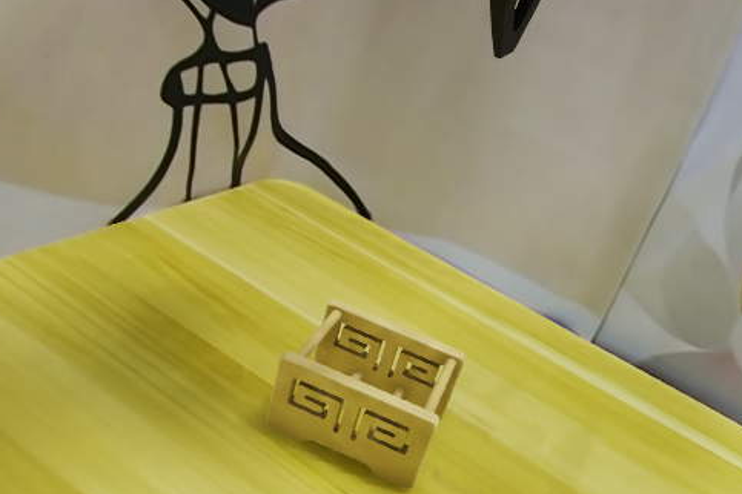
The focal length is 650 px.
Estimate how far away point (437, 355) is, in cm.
44.8
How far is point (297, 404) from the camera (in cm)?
41.0
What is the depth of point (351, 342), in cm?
46.3
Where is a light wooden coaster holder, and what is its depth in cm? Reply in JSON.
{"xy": [303, 416], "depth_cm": 40.9}
